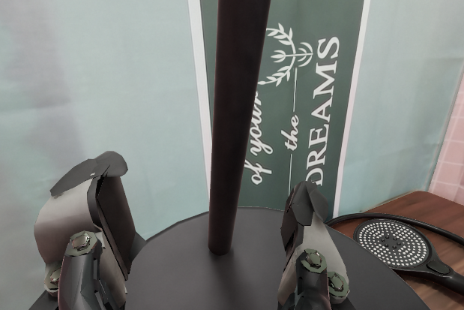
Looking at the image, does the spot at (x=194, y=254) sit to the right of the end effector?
no
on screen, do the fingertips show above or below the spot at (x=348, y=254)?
above
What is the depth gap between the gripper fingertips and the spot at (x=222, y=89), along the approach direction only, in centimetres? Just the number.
1.9
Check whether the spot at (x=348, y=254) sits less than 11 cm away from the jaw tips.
no
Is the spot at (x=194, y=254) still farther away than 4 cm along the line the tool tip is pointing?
no
